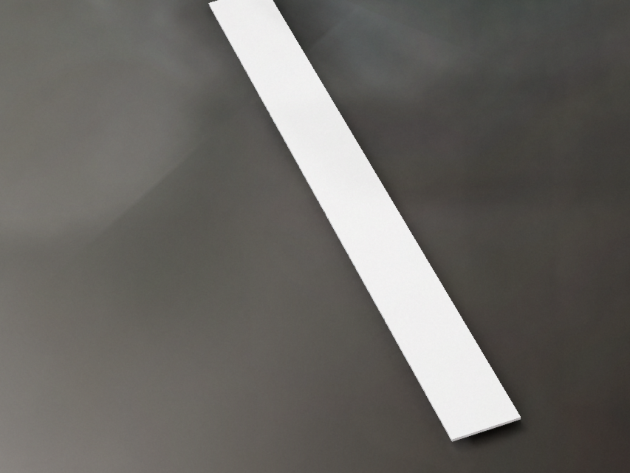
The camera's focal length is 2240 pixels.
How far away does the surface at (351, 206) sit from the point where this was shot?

Roughly 44.3 centimeters from the viewpoint.

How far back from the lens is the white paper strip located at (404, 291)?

Close to 42.4 centimeters.

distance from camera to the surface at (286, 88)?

The camera is 47.1 centimeters from the surface at (286, 88).

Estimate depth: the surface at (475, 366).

It's about 40.9 centimeters away.

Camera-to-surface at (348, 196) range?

The surface at (348, 196) sits about 44.5 centimeters away.

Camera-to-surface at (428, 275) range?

About 42.7 centimeters.

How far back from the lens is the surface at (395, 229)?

Depth: 43.7 centimeters.

